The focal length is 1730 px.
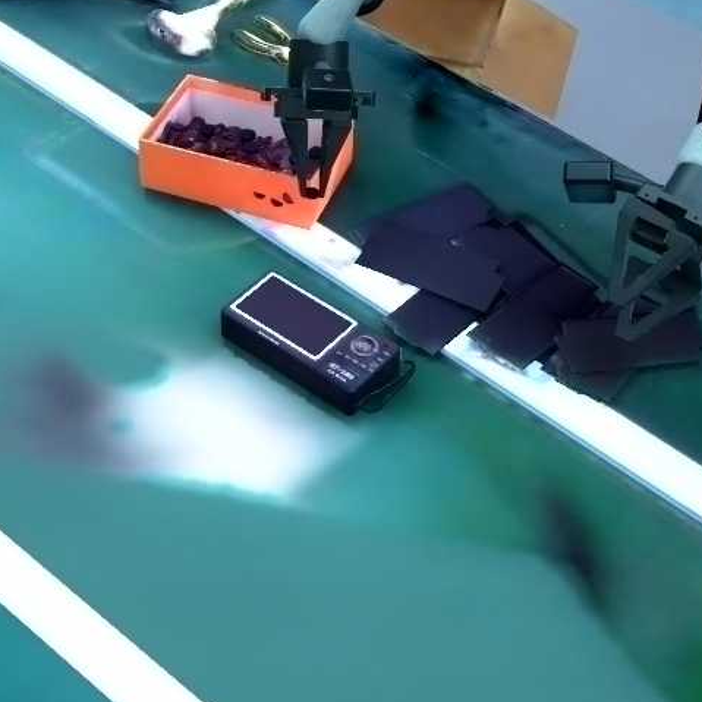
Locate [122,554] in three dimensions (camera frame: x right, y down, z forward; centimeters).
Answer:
(-18.9, 16.8, 144.1)

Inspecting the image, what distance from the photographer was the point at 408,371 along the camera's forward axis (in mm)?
1564

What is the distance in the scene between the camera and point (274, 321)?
1.581 m

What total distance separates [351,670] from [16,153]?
27.56 inches

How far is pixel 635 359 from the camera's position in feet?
5.235

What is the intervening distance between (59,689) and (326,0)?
0.649 m

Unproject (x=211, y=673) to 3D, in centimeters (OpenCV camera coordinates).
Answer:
(-10.9, 25.0, 136.8)

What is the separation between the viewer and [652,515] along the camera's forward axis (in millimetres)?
1493

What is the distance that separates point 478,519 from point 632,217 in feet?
0.939

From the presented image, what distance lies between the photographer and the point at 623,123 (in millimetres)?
2945

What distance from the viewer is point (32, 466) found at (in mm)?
1499

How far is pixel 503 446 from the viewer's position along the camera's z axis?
153.8 centimetres

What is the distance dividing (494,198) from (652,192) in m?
0.343

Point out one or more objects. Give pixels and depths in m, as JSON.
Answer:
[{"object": "flat black cover", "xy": [525, 257], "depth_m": 1.682}]

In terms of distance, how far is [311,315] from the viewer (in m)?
1.588
